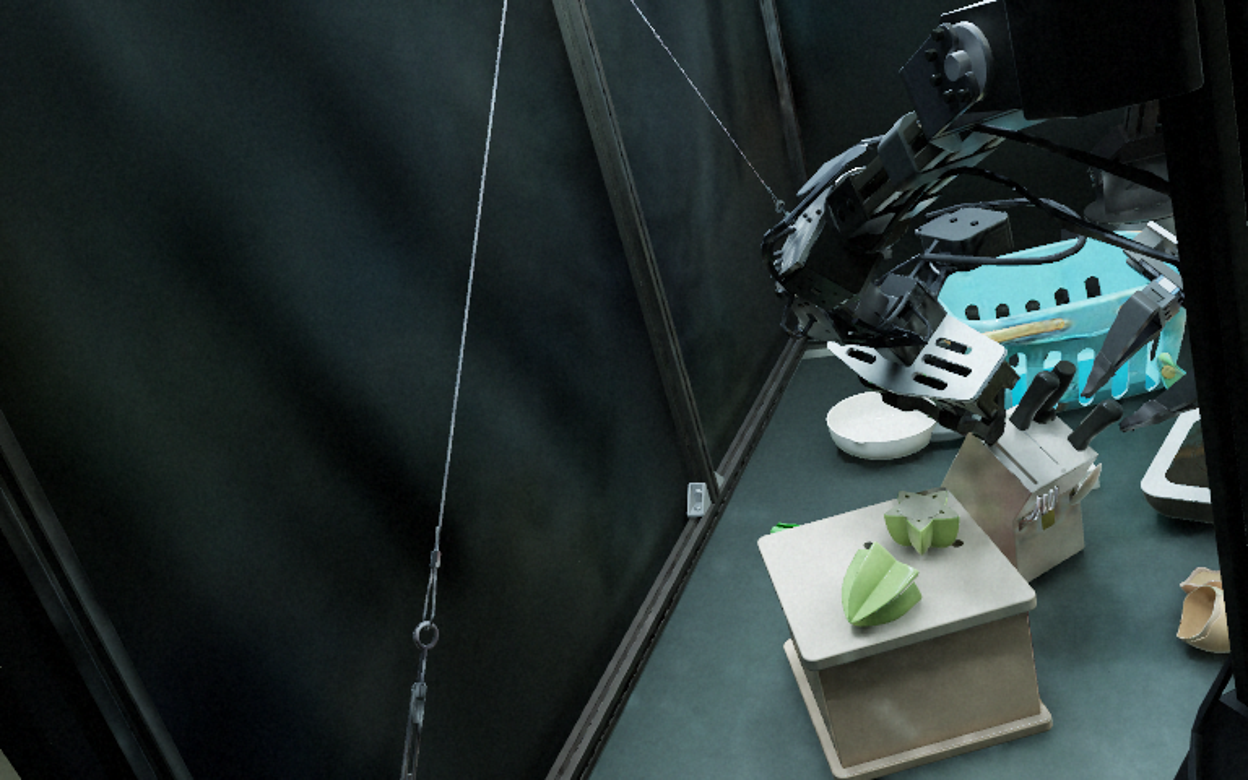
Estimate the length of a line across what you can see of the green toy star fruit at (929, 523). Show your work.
True span ≈ 4.8 cm
Endpoints: (886, 523), (960, 523)
Span in pixels = 960 - 886 = 74 px
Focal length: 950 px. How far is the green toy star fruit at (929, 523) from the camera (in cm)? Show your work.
Distance from the camera = focal length × true span / span in pixels = 950 × 4.8 / 74 = 61.6 cm
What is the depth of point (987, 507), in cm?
74.6
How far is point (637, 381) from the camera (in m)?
0.882
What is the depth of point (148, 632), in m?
0.420
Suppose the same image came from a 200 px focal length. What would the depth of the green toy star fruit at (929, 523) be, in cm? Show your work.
Distance from the camera = focal length × true span / span in pixels = 200 × 4.8 / 74 = 13.0 cm
